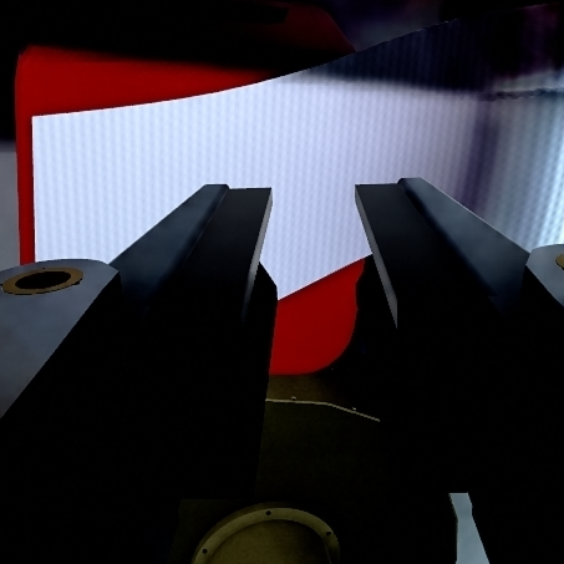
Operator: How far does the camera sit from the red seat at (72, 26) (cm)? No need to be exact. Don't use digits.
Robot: Forty-four centimetres.
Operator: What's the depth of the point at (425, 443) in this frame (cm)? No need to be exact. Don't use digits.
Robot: Six centimetres.
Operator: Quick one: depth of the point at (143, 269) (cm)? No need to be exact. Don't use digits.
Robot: Six centimetres.
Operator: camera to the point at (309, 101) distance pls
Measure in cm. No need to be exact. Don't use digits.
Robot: Forty-eight centimetres.
